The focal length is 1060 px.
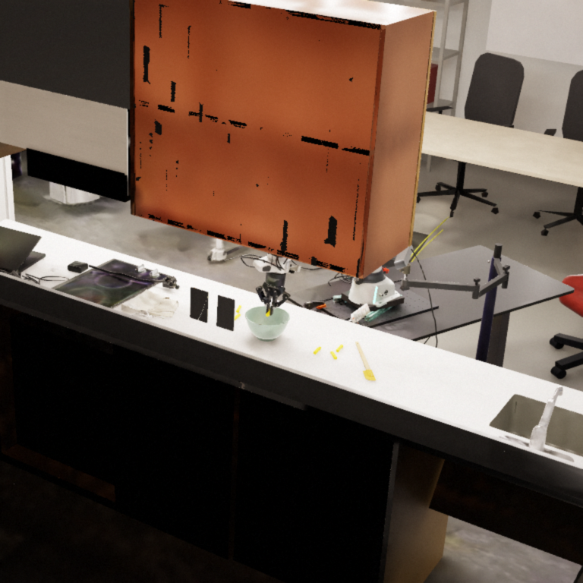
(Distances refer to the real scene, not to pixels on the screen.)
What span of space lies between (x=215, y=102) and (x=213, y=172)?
0.748ft

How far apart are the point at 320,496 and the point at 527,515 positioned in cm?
73.2

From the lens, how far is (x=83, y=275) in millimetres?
4336

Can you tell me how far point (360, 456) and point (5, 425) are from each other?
5.568ft

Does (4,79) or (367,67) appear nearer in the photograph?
(367,67)

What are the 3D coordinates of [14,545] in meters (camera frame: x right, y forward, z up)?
(-1.075, 4.109, -0.984)

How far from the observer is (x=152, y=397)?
387.5cm

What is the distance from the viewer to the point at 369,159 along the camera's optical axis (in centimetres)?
309.3

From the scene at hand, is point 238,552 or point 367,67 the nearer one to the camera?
point 367,67

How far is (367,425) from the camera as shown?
134.17 inches

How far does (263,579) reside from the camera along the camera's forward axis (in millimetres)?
4008

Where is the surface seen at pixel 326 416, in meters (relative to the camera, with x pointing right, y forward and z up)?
(0.114, 3.491, -0.411)

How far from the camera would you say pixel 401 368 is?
3773 mm

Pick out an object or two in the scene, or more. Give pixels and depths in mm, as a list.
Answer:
- mint green bowl [265,325]: 3828 mm
- beige folded cloth [156,305]: 4096 mm

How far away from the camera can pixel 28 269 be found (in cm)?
438.0

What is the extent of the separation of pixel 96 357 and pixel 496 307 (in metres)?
1.719

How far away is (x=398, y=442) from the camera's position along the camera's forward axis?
3375mm

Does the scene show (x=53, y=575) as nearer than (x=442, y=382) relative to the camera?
No
